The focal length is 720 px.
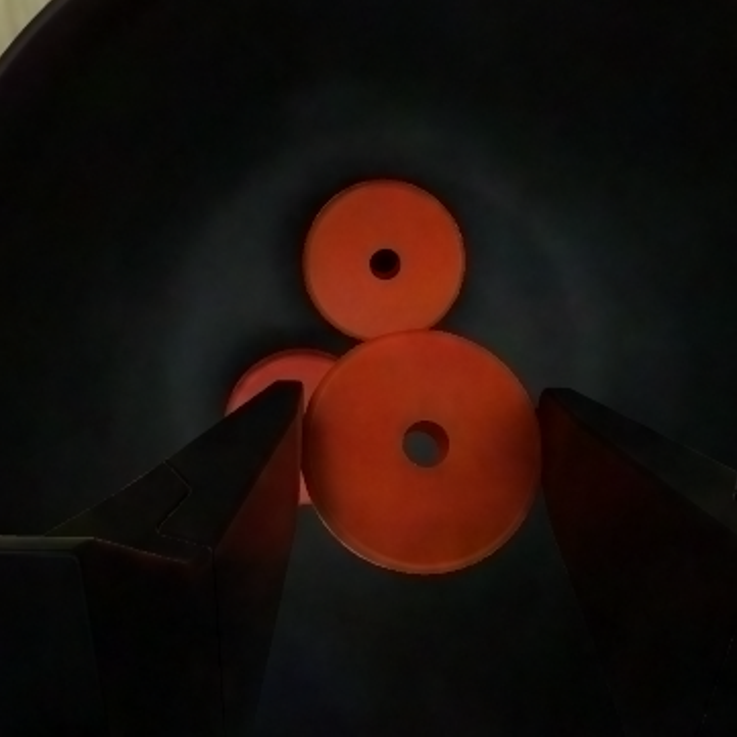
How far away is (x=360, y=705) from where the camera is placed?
165 millimetres

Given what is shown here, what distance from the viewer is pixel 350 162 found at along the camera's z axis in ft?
0.550

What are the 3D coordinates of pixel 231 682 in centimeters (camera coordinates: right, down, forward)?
(-1.3, 3.0, 7.0)

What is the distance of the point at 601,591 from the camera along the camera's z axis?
8.9cm

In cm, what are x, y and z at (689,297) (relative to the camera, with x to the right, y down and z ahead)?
(7.2, -1.6, 16.3)

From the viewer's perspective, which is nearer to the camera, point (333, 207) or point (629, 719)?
point (629, 719)

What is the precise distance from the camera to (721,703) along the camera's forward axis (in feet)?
0.219

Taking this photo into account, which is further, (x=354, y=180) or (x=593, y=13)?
(x=354, y=180)

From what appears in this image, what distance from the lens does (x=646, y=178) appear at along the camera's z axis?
6.15 inches

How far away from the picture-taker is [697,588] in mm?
70

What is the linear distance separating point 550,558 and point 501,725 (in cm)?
4.2

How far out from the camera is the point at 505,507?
10.6 cm

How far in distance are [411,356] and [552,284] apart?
7.8cm

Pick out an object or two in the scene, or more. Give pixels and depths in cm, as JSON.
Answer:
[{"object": "red ring", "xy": [339, 472], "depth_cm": 10.6}]

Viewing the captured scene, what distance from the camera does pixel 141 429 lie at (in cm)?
17.0

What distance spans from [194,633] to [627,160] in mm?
138

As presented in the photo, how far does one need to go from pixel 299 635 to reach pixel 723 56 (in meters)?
0.149
